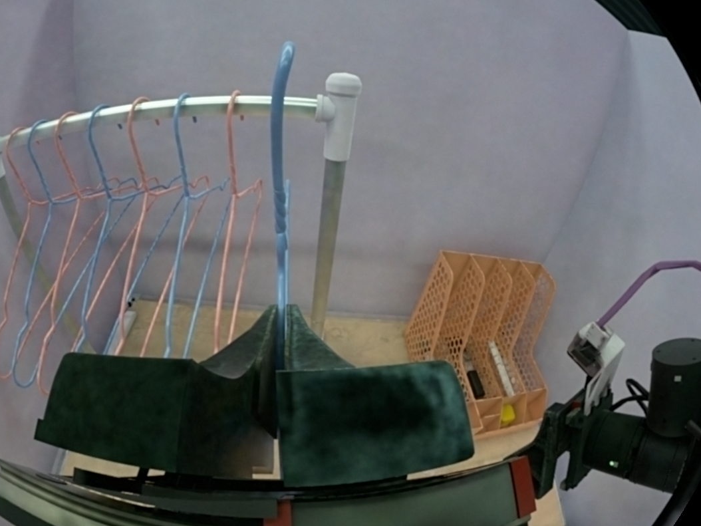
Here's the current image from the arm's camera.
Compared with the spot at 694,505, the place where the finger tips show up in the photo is higher.
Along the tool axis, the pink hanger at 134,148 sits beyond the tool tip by 16.8 cm.
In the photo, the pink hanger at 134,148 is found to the left of the gripper.
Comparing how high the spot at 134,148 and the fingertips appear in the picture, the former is higher.
